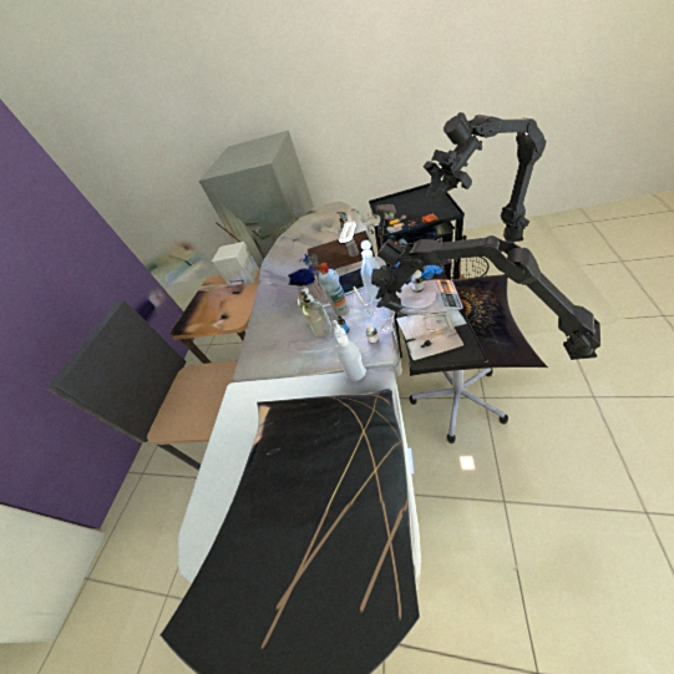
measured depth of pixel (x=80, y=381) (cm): 121.2
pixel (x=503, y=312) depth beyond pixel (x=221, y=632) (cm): 63.7
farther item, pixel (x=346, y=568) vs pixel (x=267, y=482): pixel (x=267, y=482)
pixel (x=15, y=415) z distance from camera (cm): 150.0
